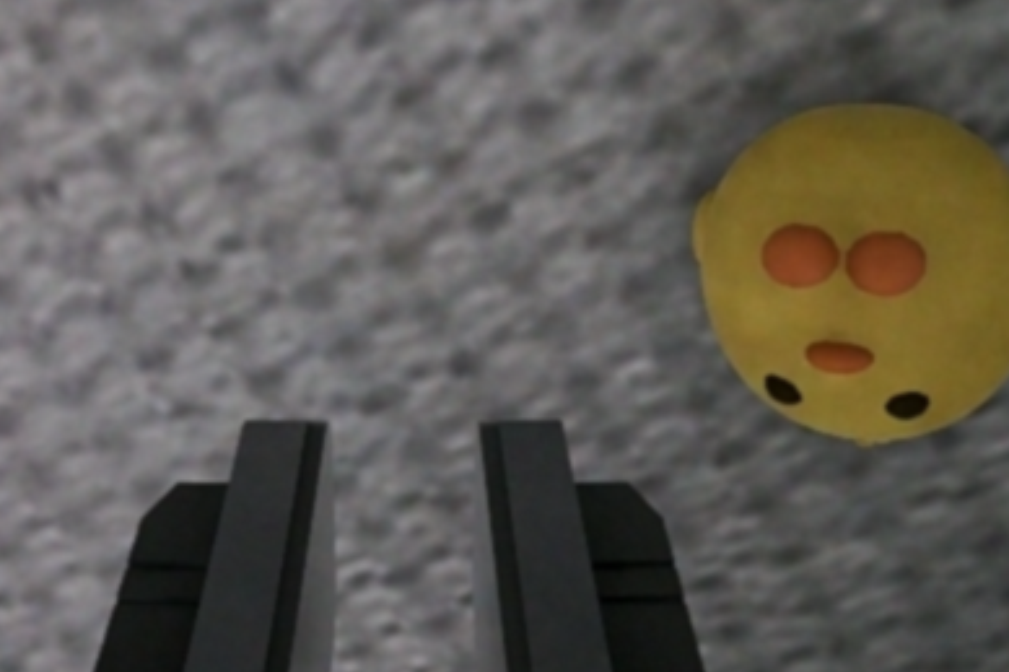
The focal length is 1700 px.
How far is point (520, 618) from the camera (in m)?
0.11
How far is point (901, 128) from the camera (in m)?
0.17
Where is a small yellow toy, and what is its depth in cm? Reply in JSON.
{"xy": [898, 302], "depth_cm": 16.1}
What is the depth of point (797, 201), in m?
0.16
